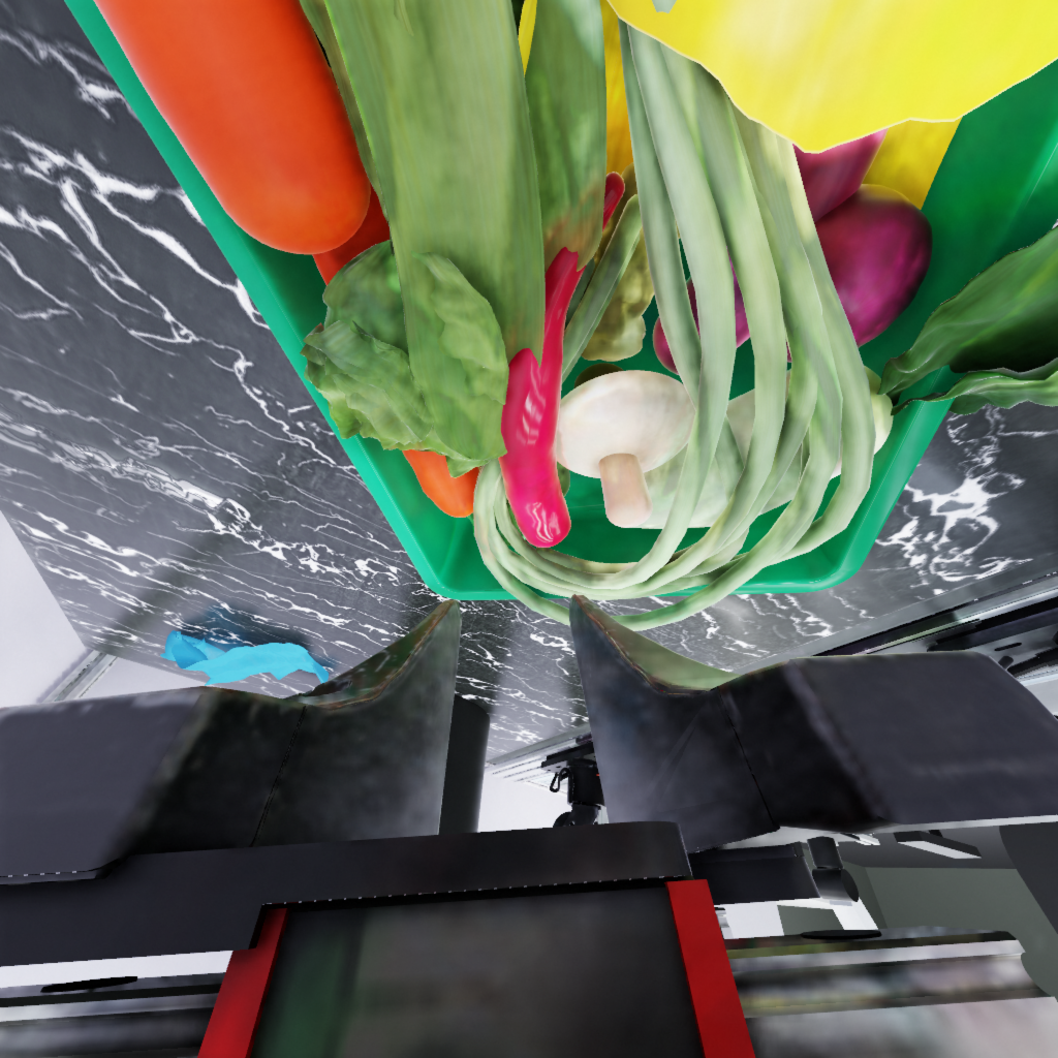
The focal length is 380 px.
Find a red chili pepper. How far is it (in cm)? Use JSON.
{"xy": [522, 465], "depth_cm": 16.4}
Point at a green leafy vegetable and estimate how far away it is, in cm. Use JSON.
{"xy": [486, 125], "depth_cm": 9.5}
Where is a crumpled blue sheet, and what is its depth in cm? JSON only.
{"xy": [252, 656], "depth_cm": 50.6}
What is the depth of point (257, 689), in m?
0.647
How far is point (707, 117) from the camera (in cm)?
7.8
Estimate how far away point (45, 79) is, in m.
0.152
